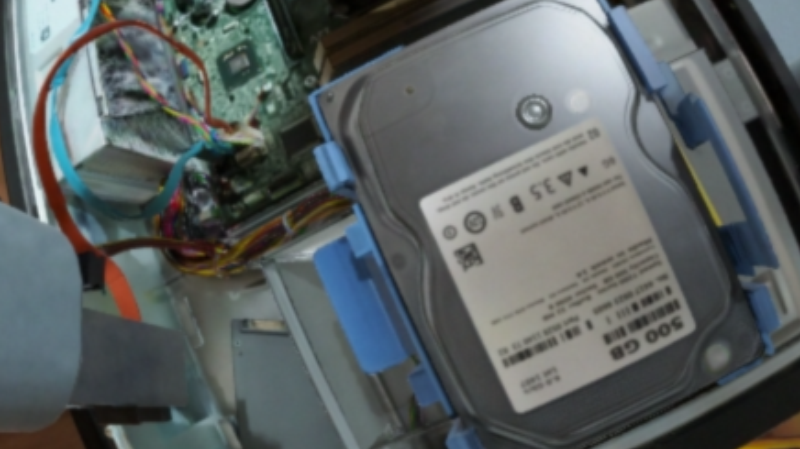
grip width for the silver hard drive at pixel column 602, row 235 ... 4.5in
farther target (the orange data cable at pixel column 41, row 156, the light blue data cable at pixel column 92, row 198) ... The light blue data cable
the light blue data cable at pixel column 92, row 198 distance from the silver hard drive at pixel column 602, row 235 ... 9.0in
